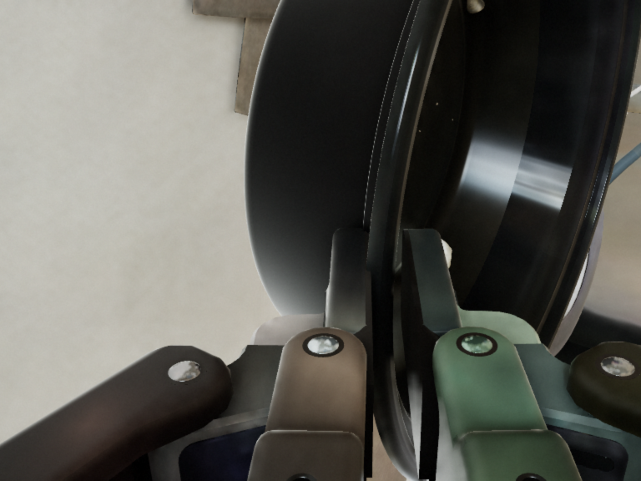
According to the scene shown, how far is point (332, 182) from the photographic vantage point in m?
0.15

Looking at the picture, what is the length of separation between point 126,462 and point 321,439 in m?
0.03

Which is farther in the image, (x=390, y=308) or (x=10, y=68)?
(x=10, y=68)

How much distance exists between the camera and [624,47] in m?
0.25

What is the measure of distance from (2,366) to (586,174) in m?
0.22

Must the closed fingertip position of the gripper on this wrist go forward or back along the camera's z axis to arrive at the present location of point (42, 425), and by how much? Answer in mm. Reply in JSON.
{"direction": "back", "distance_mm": 58}

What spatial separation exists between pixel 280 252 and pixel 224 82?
15.3 cm

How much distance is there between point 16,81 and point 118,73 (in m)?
0.04

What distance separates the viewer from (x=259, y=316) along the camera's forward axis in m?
0.36

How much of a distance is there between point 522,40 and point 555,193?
0.06 meters

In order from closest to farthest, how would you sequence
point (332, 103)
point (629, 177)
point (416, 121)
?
point (416, 121), point (332, 103), point (629, 177)

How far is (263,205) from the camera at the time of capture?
0.17m

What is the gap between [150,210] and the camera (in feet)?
0.94

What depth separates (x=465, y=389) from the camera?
0.09 m

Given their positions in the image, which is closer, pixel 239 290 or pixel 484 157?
pixel 484 157

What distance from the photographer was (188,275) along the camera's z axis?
1.028 feet

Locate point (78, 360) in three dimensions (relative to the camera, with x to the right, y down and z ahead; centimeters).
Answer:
(-9.0, 4.5, 27.7)

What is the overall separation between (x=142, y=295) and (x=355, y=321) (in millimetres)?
198

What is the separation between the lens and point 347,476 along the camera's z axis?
0.249ft

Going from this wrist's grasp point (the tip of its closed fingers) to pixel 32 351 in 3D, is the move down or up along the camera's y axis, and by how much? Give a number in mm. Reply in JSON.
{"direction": "down", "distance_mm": 33}

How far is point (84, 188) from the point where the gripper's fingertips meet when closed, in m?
0.15

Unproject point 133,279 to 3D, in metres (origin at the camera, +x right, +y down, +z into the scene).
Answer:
(-0.073, 0.015, 0.289)

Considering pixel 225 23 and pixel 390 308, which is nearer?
pixel 390 308

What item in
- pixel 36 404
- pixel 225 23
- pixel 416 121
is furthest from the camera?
pixel 225 23

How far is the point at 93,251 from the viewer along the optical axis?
0.887 feet

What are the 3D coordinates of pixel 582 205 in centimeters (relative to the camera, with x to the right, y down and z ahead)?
(9.7, -1.3, 26.7)

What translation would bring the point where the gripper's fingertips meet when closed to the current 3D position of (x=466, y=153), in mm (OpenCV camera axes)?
(43, -40, 129)
